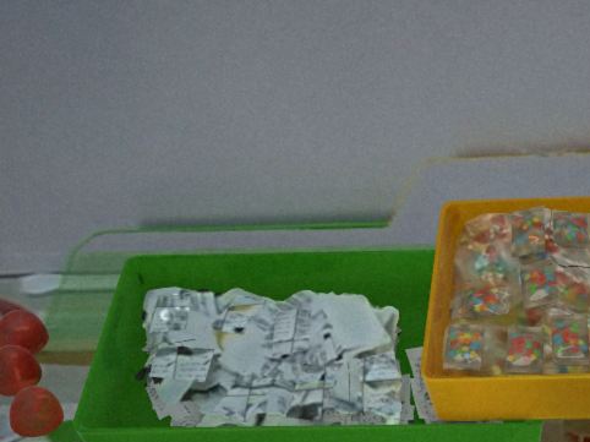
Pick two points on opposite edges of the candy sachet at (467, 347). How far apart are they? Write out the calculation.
Real span ≈ 1.8 cm
Opposite edges: (446, 345), (482, 349)
Span in the image = √((482 − 446)² + (349 − 345)²) = 36 px
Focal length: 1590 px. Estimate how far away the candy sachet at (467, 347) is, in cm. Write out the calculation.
Depth = focal length × real span ÷ span in the image = 1590 × 1.8 ÷ 36 = 79.5 cm
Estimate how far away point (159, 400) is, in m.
0.884
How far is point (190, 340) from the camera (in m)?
0.896
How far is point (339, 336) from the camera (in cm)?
88.2
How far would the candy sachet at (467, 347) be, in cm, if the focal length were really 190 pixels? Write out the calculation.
Depth = focal length × real span ÷ span in the image = 190 × 1.8 ÷ 36 = 9.5 cm
